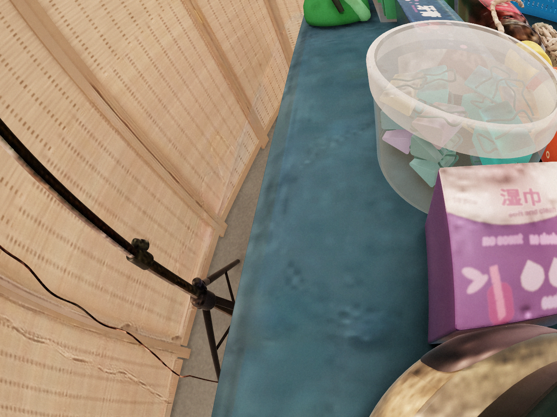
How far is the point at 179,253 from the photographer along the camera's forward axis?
0.92m

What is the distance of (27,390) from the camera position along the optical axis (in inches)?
13.93

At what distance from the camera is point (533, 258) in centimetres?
6.6

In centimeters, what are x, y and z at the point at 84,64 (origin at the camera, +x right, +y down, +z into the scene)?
(-48.7, -36.3, 52.9)

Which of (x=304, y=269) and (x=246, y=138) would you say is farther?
(x=246, y=138)

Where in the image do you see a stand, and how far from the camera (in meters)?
[35,170], 0.222 meters

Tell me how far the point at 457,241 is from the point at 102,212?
75.3 centimetres

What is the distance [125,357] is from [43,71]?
0.78 m

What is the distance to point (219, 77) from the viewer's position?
40.09 inches

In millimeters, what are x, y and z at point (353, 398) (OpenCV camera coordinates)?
(33, 84, 103)

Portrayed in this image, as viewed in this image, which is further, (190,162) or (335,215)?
(190,162)

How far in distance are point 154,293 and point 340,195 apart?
2.658 feet

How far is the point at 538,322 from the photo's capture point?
6.6 cm

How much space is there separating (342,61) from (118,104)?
671 mm

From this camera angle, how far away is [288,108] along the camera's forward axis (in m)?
0.22

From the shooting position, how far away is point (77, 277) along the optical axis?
0.55 metres

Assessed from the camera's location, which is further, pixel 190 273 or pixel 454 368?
pixel 190 273

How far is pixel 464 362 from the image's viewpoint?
0.174 ft
